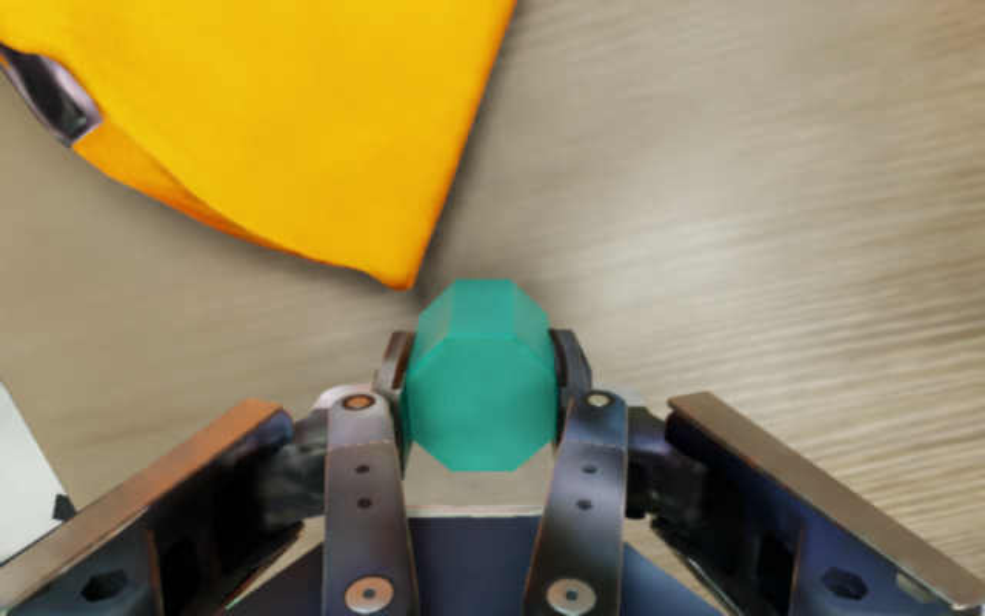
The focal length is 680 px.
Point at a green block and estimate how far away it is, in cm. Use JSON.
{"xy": [479, 368], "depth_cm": 15.7}
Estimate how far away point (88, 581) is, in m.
0.093
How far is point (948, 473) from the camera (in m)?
0.226
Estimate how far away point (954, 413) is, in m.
0.218
